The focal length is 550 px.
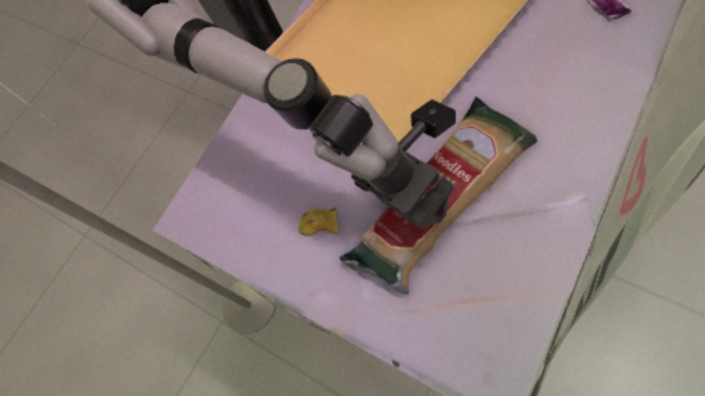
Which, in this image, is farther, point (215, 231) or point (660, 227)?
point (660, 227)

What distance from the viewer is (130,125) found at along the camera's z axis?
6.365 feet

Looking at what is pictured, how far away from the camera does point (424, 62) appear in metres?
0.88

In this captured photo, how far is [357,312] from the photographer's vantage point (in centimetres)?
74.3

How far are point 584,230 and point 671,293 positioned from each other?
81.2cm

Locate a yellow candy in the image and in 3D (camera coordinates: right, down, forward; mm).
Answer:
[306,227], at (-68, 43, 802)

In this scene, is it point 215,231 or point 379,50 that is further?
point 379,50

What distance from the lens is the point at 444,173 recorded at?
0.76 metres

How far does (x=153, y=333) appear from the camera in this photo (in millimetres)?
1607

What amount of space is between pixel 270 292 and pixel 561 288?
39.3 cm

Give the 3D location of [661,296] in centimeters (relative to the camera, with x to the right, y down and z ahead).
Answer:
(76.3, 24.3, 134.8)

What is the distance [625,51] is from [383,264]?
48.1cm

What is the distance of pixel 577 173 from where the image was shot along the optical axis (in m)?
0.75

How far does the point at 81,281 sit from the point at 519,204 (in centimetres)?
148.6

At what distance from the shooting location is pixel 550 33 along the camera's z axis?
848 mm

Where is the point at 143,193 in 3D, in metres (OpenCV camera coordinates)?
(-0.692, -0.016, 1.812)

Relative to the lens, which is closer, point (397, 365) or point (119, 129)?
point (397, 365)

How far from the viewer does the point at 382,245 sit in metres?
0.73
